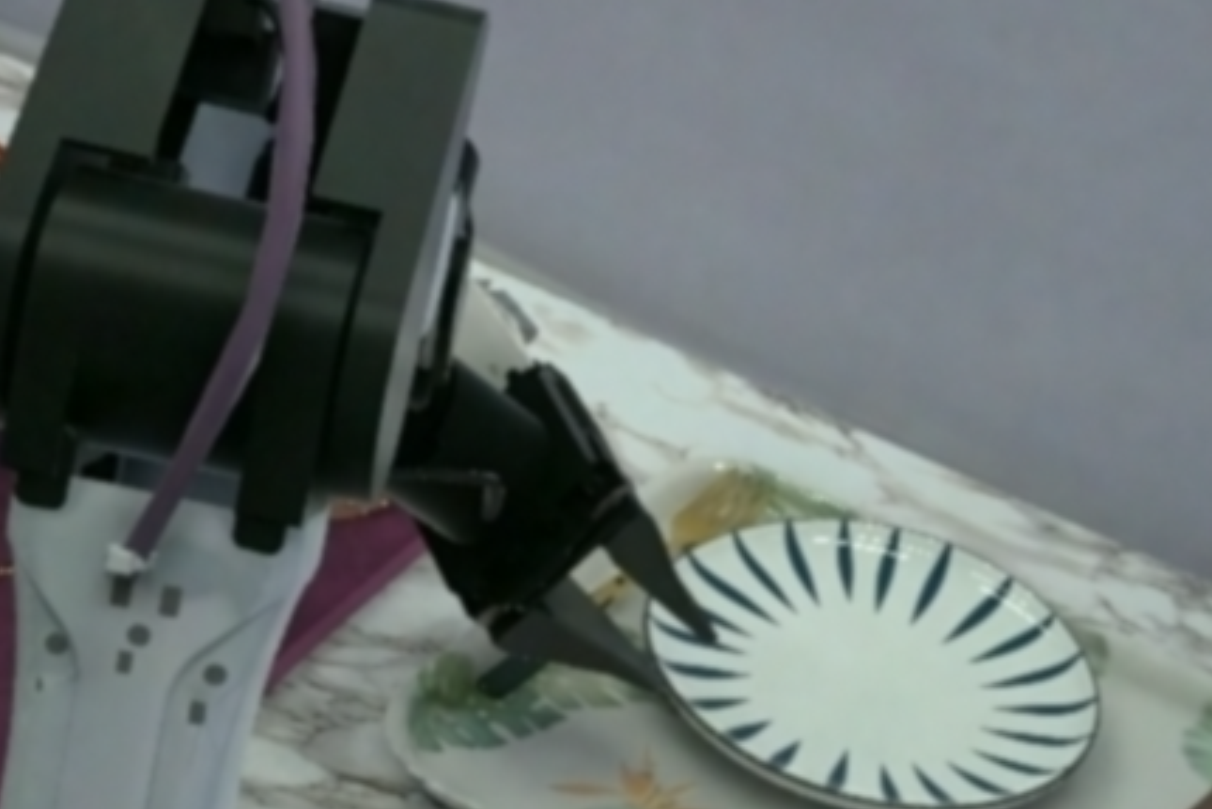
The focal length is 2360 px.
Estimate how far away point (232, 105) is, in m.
0.560
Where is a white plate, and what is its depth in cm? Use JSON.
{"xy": [801, 621], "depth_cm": 108.3}
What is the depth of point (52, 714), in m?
0.515
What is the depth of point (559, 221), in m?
1.297
